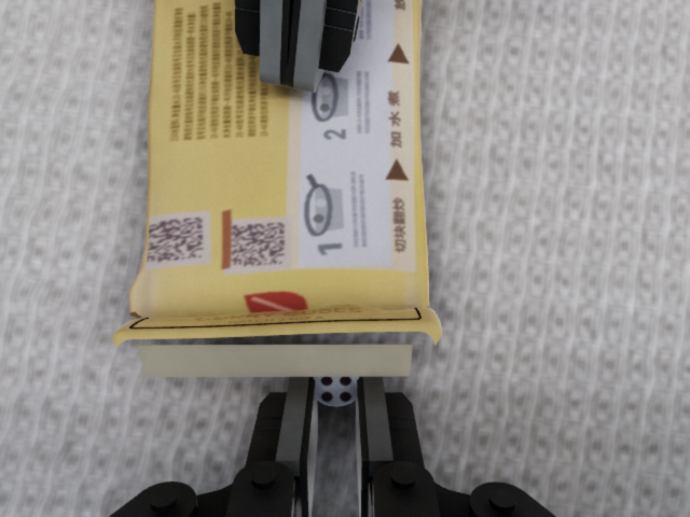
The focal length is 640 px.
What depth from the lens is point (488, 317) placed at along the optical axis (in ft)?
0.594

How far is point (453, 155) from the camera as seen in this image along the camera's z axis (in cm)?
18.7

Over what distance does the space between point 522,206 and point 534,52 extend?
0.155ft

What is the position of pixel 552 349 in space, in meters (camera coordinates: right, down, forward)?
(0.058, 0.026, 0.180)

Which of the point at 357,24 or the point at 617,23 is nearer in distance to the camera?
the point at 357,24

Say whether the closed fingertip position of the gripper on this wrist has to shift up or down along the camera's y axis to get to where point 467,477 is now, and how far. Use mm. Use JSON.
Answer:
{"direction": "down", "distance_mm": 19}

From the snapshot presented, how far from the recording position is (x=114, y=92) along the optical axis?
18.9 cm

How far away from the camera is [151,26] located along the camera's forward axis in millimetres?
191

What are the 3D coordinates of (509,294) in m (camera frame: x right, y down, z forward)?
(0.047, 0.010, 0.182)

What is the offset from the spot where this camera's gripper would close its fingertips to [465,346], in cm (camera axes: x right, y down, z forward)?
(3.6, -1.6, 1.6)

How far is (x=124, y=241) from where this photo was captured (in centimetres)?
18.3

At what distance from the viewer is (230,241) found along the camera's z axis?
0.163 m

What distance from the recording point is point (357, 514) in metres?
0.174

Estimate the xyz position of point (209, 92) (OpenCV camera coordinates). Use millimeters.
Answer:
(-36, -44, 168)

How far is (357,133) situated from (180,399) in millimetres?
88

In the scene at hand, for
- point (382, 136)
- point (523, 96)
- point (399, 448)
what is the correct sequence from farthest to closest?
1. point (523, 96)
2. point (382, 136)
3. point (399, 448)

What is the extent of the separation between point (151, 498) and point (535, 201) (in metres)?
0.128

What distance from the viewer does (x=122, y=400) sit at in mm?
177

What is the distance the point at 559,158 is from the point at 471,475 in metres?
0.094

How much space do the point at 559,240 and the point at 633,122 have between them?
4.2 centimetres

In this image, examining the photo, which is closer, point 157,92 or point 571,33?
point 157,92

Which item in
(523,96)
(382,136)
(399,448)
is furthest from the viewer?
(523,96)

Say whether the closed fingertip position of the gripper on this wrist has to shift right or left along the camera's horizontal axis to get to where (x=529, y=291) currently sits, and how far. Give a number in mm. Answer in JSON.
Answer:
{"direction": "right", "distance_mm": 55}

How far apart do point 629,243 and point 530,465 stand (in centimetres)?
6.9

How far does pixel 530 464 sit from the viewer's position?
17.6 centimetres

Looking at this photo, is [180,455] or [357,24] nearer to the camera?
[357,24]

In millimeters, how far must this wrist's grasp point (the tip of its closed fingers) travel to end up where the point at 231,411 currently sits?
32
